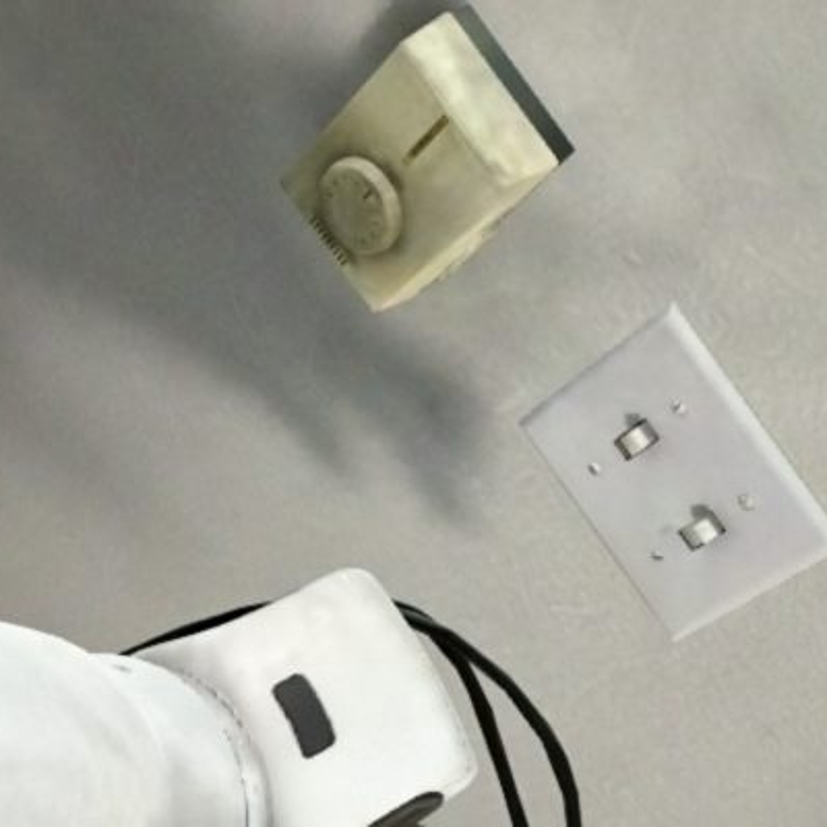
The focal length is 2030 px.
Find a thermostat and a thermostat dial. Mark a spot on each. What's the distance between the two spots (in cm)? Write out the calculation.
Thermostat: at (414, 123), depth ≈ 78.2 cm
Thermostat dial: at (366, 205), depth ≈ 81.0 cm
Difference across the image ≈ 3.5 cm
Depth difference = 81.0 - 78.2 = 2.8 cm
Straight-line distance = √(difference across the image² + depth difference²) = √(3.5² + 2.8²) = 4.5 cm
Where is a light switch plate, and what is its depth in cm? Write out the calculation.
Pixel: (712, 474)
Edge pixels: (595, 363), (761, 593)
Span in pixels = √((761 - 595)² + (593 - 363)²) = 284 px
True span ≈ 11.4 cm
Distance from the camera = focal length · true span / span in pixels = 2030 · 11.4 / 284 = 81.5 cm
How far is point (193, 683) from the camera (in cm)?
51.0
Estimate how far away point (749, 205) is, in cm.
74.4
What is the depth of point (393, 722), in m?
0.506
